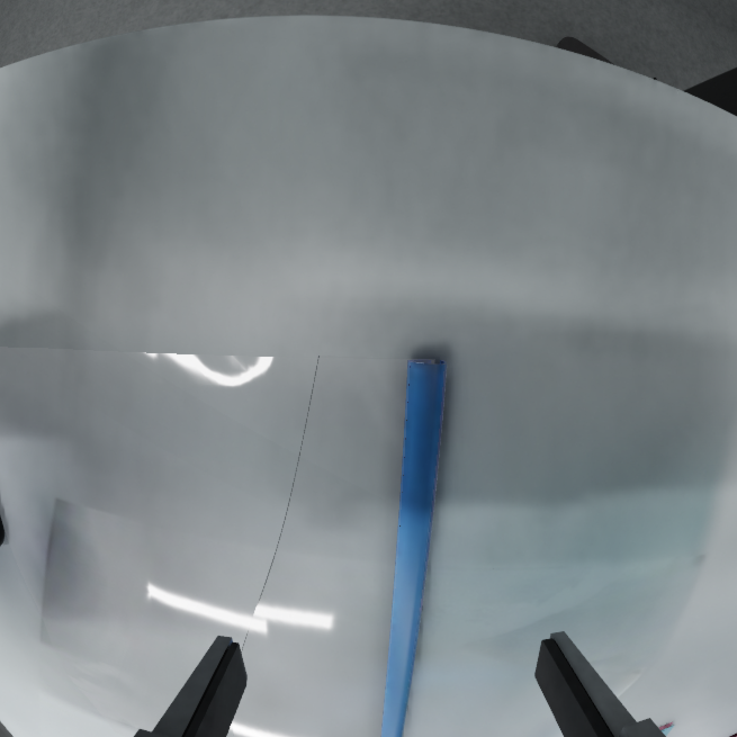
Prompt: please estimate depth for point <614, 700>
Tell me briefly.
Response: Roughly 6.7 centimeters.

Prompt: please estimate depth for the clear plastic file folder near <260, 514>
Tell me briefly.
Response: Roughly 15.3 centimeters.

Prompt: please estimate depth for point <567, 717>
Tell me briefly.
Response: Roughly 7.3 centimeters.

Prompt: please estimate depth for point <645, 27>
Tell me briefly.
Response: Roughly 69.7 centimeters.

